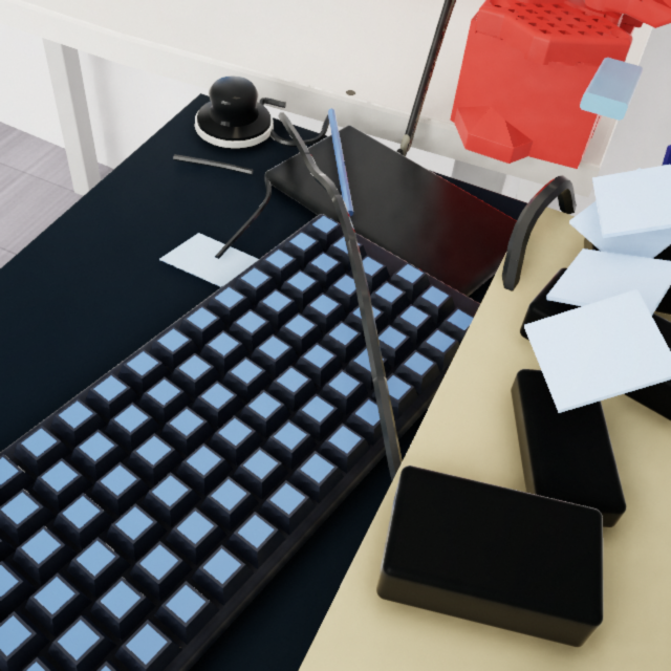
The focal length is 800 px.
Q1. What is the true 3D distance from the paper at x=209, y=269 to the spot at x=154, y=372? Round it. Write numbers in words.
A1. Nine centimetres.

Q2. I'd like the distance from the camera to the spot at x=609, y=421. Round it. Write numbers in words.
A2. Thirty centimetres.

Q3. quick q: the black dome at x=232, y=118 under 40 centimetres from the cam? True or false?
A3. False.

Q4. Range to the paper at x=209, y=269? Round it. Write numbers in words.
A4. Forty-three centimetres.

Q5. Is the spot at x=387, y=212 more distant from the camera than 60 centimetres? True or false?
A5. False.

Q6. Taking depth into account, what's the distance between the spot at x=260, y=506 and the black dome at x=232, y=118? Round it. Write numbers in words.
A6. Twenty-eight centimetres.

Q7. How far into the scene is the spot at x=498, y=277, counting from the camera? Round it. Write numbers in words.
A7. Thirty-five centimetres.

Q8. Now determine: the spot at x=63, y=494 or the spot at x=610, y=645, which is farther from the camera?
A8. The spot at x=63, y=494.

